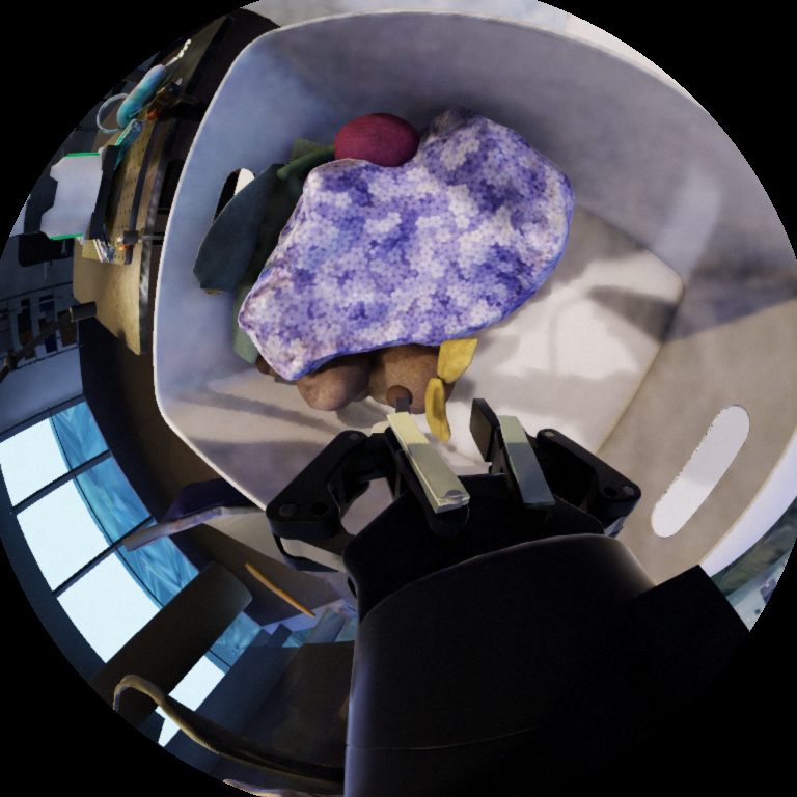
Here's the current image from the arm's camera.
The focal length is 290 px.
How far off is the spot at (293, 141) from the fingertips in each gripper direction? In millimeters, please.
Answer:
Left 108 millimetres, up 206 millimetres, forward 66 millimetres.
Give the distance from the end effector fingertips to the spot at (462, 354). In millimeters, please.
Answer:
41 millimetres.
Is the spot at (274, 252) higher or lower than the gripper's aim point in the wrist camera, and by what distance? In millimeters, please.
Answer:
Up 101 millimetres.
The spot at (274, 252): how far in front of the fingers, along the direction the hand points? In millimeters, please.
Answer:
20 millimetres.
To grab the spot at (274, 252), do I steer left or right?
Answer:
Left.
